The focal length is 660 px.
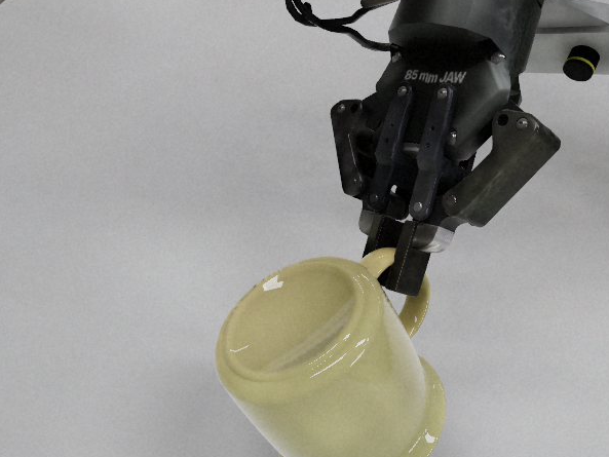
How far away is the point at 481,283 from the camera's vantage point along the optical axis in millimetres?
490

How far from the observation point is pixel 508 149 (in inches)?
11.66

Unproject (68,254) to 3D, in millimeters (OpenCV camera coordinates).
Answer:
(-168, 19, 479)

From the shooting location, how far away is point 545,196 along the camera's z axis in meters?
0.578

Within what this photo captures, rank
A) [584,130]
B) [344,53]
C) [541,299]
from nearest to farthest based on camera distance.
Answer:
1. [541,299]
2. [584,130]
3. [344,53]

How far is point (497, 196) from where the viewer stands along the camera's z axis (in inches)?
12.26

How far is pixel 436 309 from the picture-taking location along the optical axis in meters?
0.468

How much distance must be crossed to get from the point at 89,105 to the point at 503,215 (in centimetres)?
38.7

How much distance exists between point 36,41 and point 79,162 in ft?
0.701

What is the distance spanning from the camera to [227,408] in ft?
1.298

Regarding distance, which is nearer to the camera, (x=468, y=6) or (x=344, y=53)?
(x=468, y=6)

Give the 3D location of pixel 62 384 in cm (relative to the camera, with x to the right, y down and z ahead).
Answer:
(-14.5, 9.4, 40.0)

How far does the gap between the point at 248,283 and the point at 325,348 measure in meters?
0.204

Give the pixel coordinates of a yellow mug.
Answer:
(319, 390)

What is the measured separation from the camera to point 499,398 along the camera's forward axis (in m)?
0.415

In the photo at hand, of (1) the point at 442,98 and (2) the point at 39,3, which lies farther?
(2) the point at 39,3

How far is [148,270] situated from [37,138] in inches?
7.41

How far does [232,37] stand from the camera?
2.434 ft
